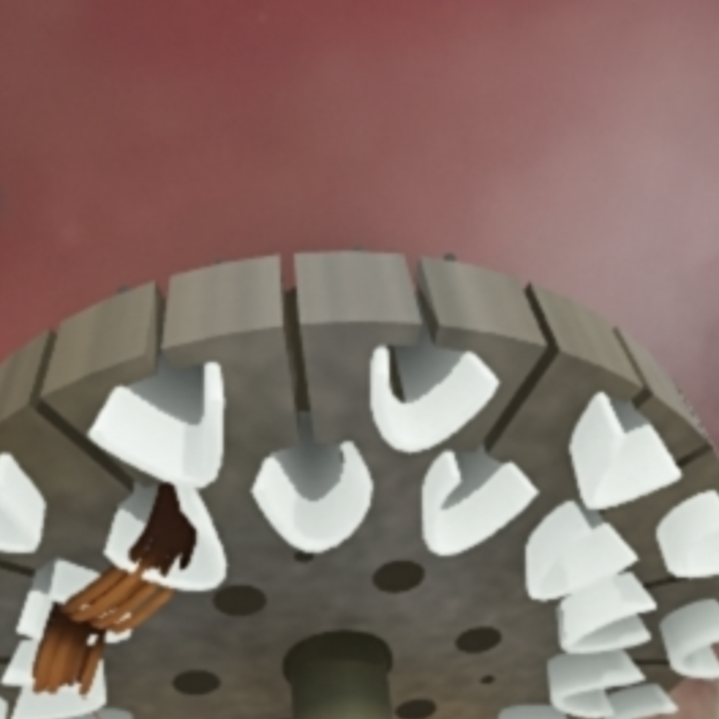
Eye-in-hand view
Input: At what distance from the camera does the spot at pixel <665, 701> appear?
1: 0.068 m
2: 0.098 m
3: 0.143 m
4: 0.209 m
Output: 3: 0.143 m
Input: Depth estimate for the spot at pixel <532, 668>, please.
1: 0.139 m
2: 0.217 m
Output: 1: 0.139 m
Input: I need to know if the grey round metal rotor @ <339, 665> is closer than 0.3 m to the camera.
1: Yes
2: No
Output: 1: Yes
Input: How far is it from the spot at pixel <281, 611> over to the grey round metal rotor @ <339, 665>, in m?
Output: 0.013 m
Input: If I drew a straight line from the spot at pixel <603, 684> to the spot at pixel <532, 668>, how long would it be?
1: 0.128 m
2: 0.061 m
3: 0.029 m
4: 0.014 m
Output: 4: 0.014 m
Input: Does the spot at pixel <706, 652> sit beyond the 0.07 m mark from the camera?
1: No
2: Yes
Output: 2: Yes
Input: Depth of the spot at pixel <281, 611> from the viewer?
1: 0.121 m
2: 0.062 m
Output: 1: 0.121 m
